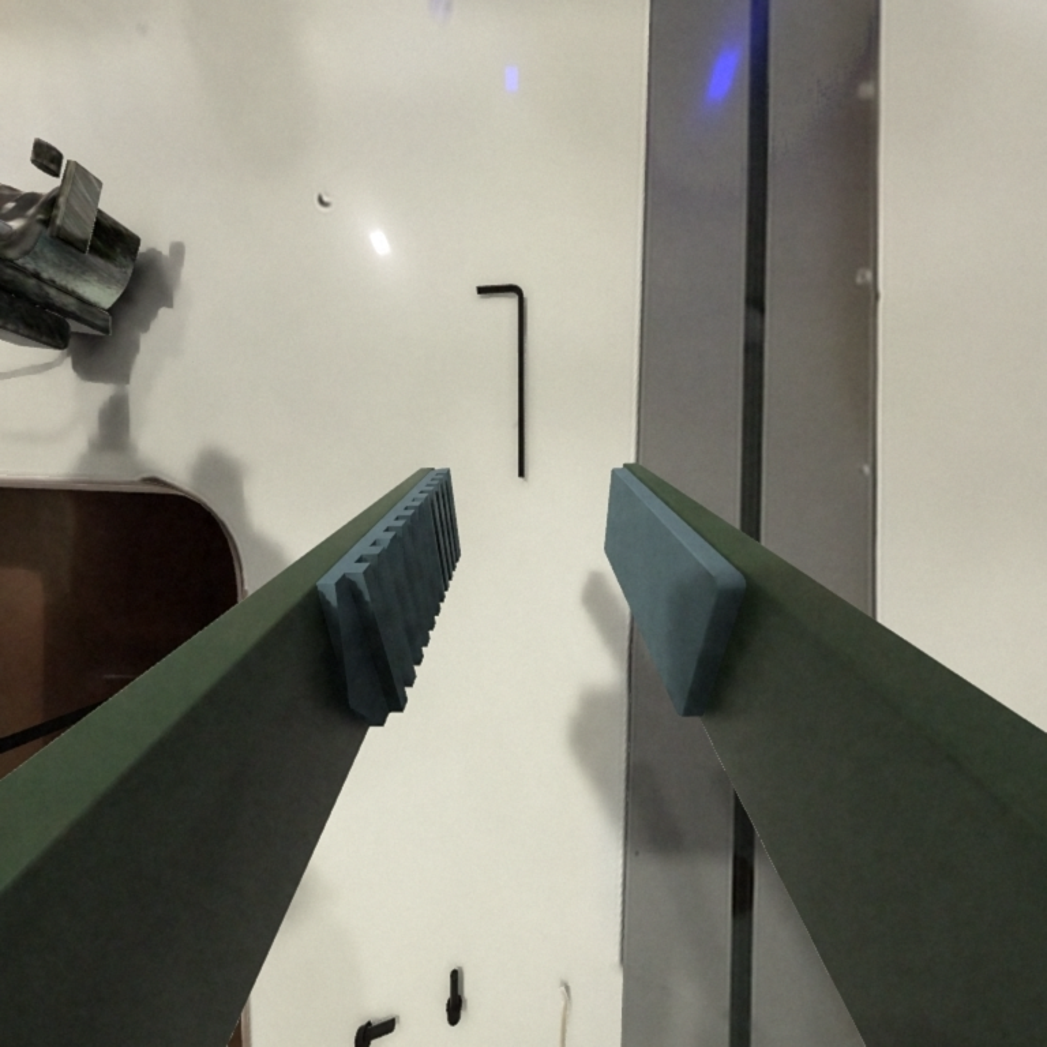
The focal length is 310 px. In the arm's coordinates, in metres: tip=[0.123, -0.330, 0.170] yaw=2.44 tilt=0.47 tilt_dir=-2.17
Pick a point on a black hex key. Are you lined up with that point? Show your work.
Black hex key: at (521, 439)
Spot straight below the gripper: (539, 525)
Error right in the image: about -0.010 m
Error up in the image: about 0.052 m
Image right, in the arm's axes = (cos(yaw), sin(yaw)) = (cos(2.44), sin(2.44)) = (-0.764, 0.645)
Image up, in the arm's axes = (-sin(yaw), cos(yaw)) = (-0.645, -0.764)
Move = error right * image right + error up * image up = -0.010 * (-0.764, 0.645) + 0.052 * (-0.645, -0.764) = (-0.026, -0.046) m
Target = tip + move = (0.123, -0.330) + (-0.026, -0.046) = (0.097, -0.376) m
Length of the move = sqrt((-0.026)^2 + (-0.046)^2) = 0.053 m
Lined up (within 0.02 m)? 0.053 >= 0.02, so no
